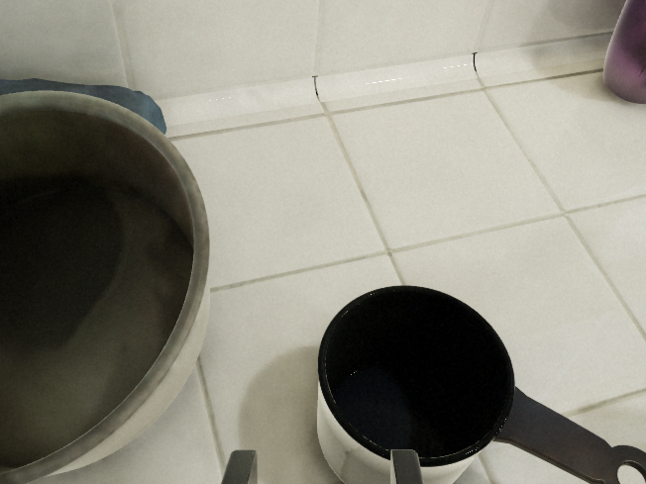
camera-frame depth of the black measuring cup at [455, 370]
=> The black measuring cup at [455, 370] sits about 32.2 cm away.
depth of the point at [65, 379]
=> The point at [65, 379] sits about 31.3 cm away.
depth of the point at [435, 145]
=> The point at [435, 145] sits about 43.7 cm away.
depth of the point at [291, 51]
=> The point at [291, 51] sits about 42.9 cm away.
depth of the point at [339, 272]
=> The point at [339, 272] sits about 37.4 cm away.
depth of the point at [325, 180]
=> The point at [325, 180] sits about 41.3 cm away.
